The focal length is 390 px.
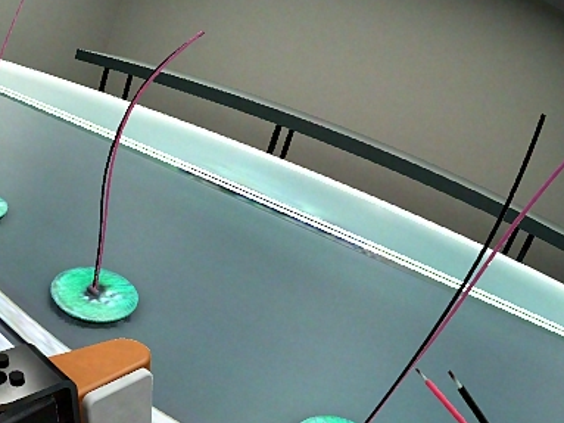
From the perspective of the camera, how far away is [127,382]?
0.299 ft

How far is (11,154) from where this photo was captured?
1.309 feet

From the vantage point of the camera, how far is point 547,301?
567 millimetres

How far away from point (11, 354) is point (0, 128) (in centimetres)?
54.8

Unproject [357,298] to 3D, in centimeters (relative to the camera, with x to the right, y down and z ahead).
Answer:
(7.3, 8.4, 36.7)

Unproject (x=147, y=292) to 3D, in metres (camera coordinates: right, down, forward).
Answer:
(-0.096, 0.057, 0.263)

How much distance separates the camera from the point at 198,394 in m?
0.192

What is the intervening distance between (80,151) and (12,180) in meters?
0.165

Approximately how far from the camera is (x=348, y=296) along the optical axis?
364 millimetres

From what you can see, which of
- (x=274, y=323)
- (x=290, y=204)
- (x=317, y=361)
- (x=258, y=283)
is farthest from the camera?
(x=290, y=204)

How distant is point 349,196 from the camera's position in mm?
769

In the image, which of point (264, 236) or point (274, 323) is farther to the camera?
point (264, 236)

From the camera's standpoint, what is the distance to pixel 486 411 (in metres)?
0.246

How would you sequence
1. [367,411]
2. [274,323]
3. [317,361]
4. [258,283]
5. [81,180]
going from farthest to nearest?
[81,180] > [258,283] > [274,323] > [317,361] > [367,411]

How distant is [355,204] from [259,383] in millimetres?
544

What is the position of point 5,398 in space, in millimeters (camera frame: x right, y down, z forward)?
(-59, 39, 62)

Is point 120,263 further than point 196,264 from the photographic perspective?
No

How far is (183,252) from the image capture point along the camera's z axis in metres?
0.337

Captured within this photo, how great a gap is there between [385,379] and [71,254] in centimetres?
25.2

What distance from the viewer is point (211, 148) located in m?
0.762

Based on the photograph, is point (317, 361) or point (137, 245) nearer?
point (317, 361)

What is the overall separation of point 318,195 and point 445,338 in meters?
0.390

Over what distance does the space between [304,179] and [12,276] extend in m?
0.613
